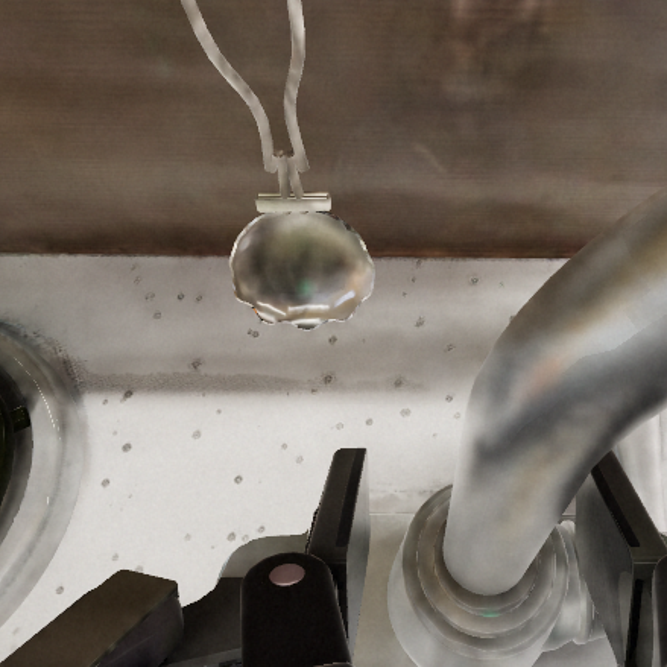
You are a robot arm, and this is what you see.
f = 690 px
end effector advance needed to reach the hanging ladle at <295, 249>	0.063 m
Vertical TCP aim correction toward the hanging ladle (wrist cam)	up
the hanging ladle left/right of gripper	left
tool tip to the surface at <439, 202>	0.149 m
